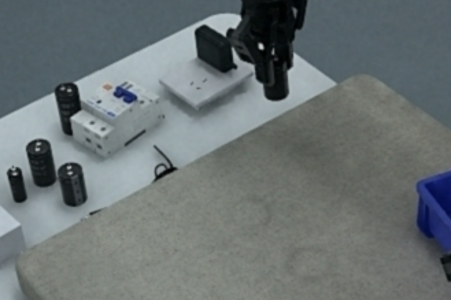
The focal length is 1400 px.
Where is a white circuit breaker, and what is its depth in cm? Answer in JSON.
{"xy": [108, 126], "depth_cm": 172.5}
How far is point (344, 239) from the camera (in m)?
1.525
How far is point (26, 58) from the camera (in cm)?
314.6
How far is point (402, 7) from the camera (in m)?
3.170
